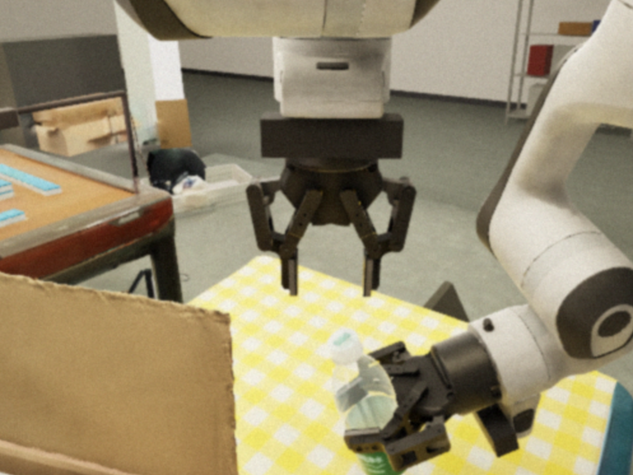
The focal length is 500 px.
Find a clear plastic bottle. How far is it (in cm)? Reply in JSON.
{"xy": [364, 387], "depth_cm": 47.7}
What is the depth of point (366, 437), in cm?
48.3
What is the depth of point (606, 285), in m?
0.42
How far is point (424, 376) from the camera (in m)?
0.52
